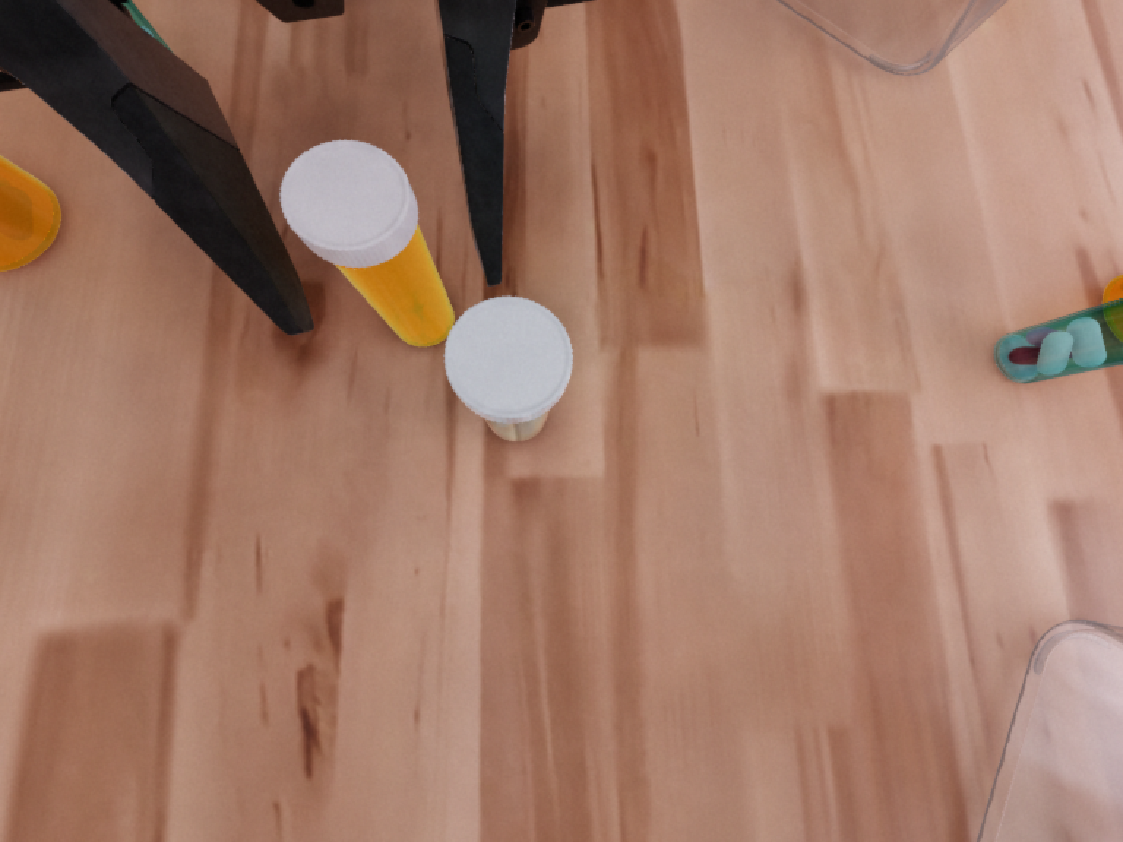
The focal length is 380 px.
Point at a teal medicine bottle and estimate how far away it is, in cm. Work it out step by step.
Location: (1057, 341)
Edge pixels: (1056, 318), (1067, 375)
Size in the image = √((1067 - 1056)² + (375 - 318)²) = 58 px
Physical size ≈ 2.2 cm
Distance = focal length · physical size / size in the image = 380 · 2.2 / 58 = 14.4 cm
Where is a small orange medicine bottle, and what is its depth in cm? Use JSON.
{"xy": [410, 310], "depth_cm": 11.0}
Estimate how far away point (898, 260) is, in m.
0.164
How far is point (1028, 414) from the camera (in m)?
0.158
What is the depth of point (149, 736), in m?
0.113
